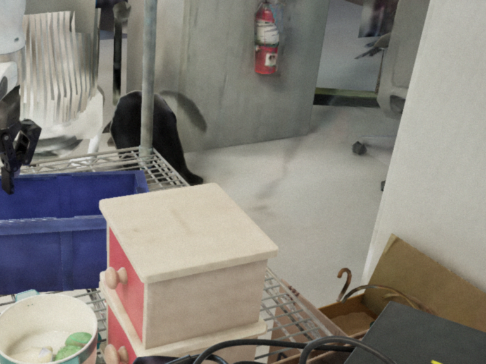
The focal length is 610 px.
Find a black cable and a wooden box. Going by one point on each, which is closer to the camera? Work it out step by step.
Black cable: at (387, 360), depth ≈ 38.0 cm
Wooden box: at (164, 279), depth ≈ 57.4 cm
Compare the depths: 38.0 < 57.4
Closer: black cable
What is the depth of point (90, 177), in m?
0.93
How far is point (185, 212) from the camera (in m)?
0.67
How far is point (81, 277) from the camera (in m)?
0.87
